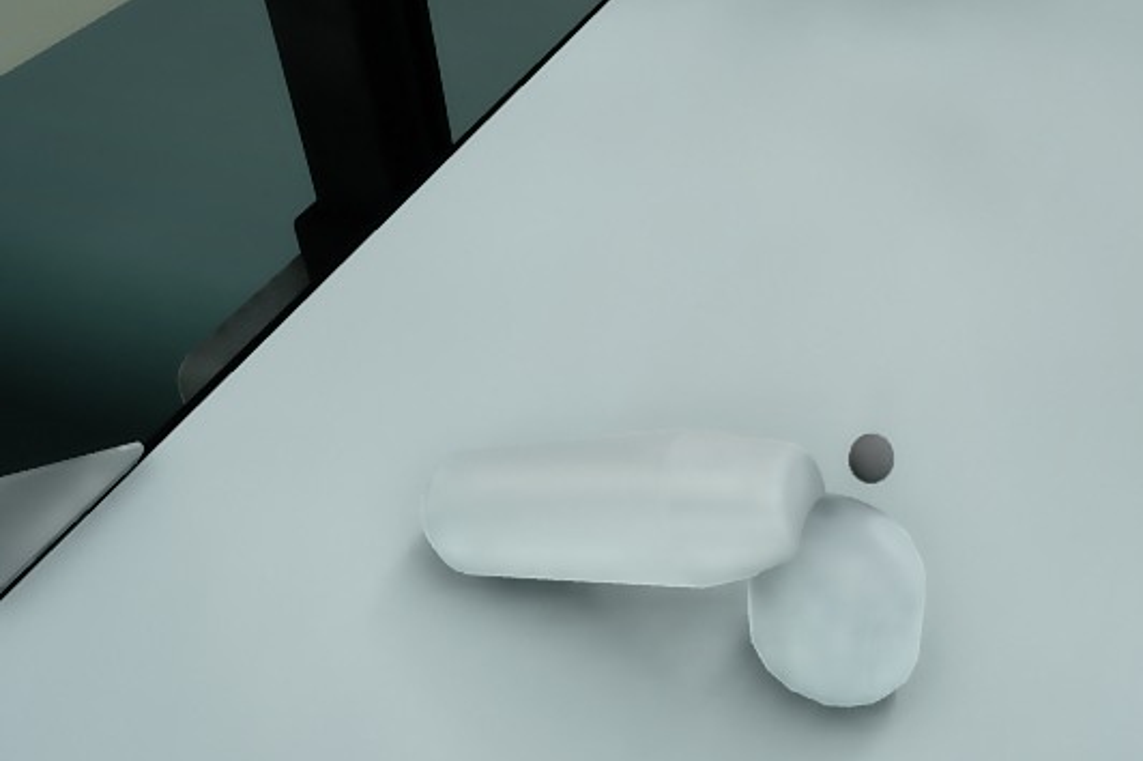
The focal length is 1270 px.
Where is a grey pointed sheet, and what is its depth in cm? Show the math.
Location: (26, 514)
Edges: (25, 470), (74, 522)
Span in pixels = sqrt((74 - 25)^2 + (522 - 470)^2) = 71 px
Physical span ≈ 1.9 cm
Distance from the camera = focal length * physical span / span in pixels = 1270 * 1.9 / 71 = 34.0 cm
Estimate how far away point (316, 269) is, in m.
1.307
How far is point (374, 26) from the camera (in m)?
1.132
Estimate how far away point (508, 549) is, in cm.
29.6
